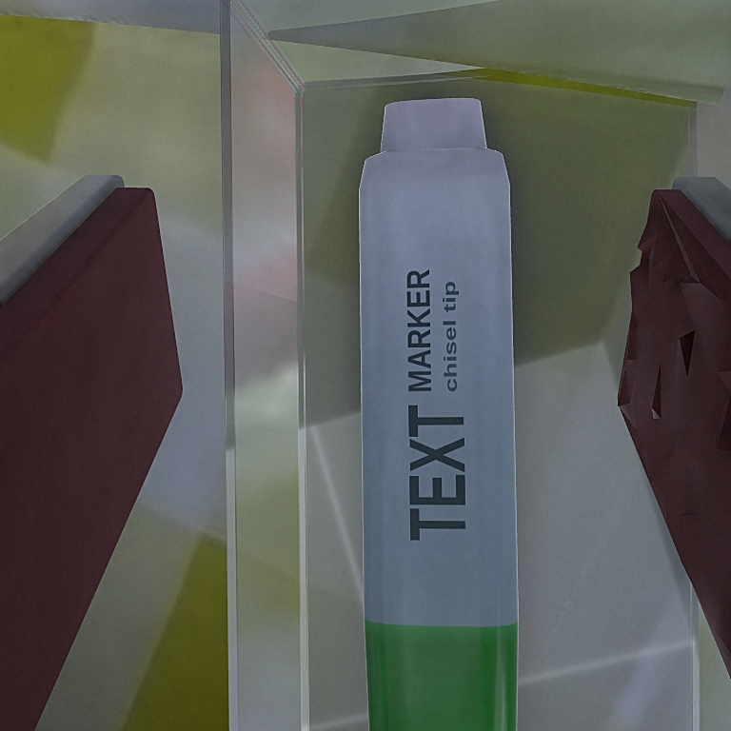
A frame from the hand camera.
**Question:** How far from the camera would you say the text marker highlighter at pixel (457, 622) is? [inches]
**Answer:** 5.2 inches

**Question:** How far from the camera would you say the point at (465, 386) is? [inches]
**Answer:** 5.2 inches

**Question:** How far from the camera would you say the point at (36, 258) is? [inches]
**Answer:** 2.2 inches

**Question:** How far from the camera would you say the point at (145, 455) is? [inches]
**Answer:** 2.7 inches

